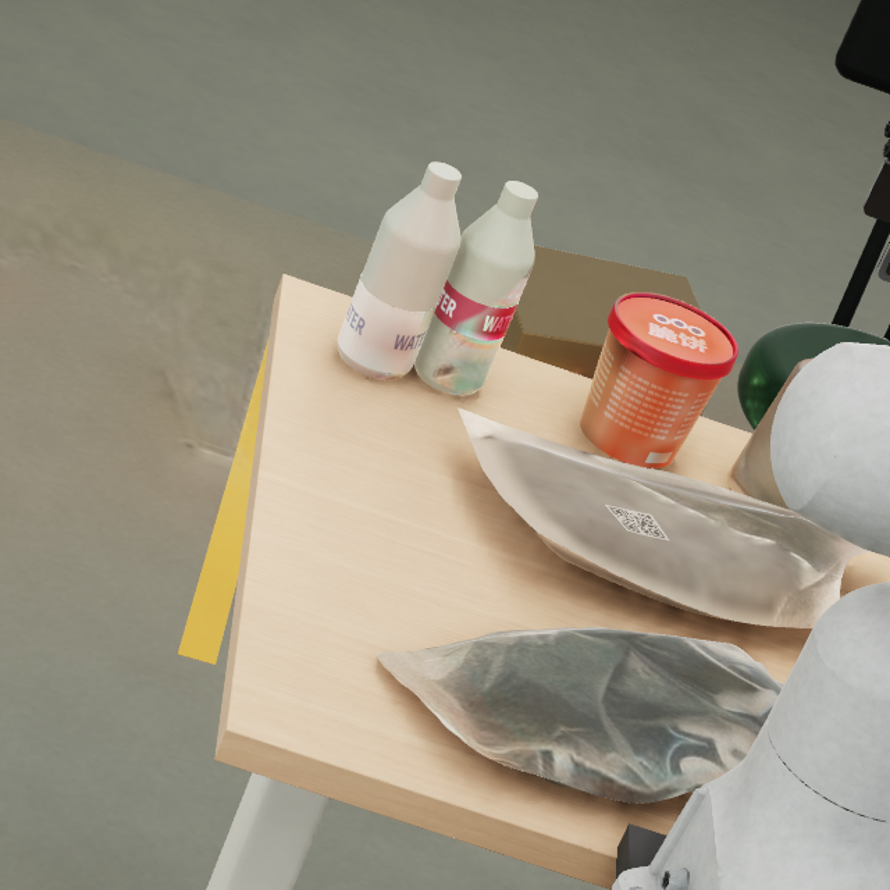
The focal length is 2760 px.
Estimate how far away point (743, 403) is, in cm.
282.8
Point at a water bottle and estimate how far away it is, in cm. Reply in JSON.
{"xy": [398, 285], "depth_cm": 202.7}
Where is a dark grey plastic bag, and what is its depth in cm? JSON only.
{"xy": [594, 680], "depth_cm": 176.0}
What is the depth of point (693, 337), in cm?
208.7
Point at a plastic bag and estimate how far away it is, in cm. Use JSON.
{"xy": [783, 575], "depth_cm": 194.5}
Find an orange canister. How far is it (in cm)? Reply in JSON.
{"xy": [622, 395], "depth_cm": 207.2}
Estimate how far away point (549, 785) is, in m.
1.71
